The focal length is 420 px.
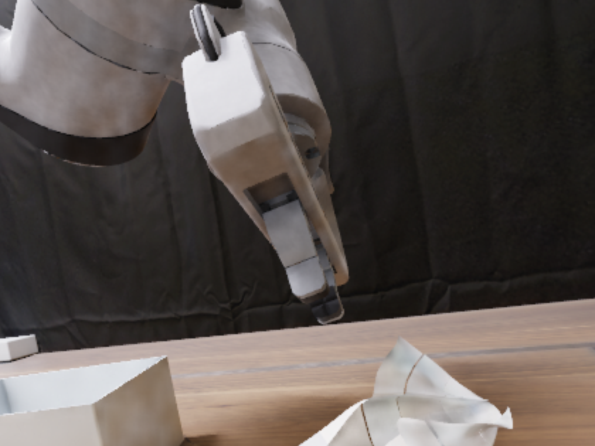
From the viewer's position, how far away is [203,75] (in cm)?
20.3

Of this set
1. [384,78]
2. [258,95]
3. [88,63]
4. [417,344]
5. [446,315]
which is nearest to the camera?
[258,95]

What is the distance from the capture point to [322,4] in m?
0.801

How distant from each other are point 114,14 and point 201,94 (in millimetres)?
106

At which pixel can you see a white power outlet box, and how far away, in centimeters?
(24, 347), 97.8 centimeters

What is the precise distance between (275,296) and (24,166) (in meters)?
0.648

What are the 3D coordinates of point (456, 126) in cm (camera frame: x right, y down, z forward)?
(26.3, -15.0, 72.5)

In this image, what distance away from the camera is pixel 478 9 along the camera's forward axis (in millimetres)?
721

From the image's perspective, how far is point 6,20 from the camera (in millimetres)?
1012

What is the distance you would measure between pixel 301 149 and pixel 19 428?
0.823ft

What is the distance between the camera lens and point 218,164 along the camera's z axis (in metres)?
0.191

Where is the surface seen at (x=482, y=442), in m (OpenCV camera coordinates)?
(0.095, 0.113, 0.198)

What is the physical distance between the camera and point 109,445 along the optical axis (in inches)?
10.02

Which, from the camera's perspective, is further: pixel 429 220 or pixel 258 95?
pixel 429 220

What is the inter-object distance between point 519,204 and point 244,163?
2.053 feet

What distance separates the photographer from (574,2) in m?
0.676

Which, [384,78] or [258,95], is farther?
[384,78]

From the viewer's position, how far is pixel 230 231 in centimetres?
85.5
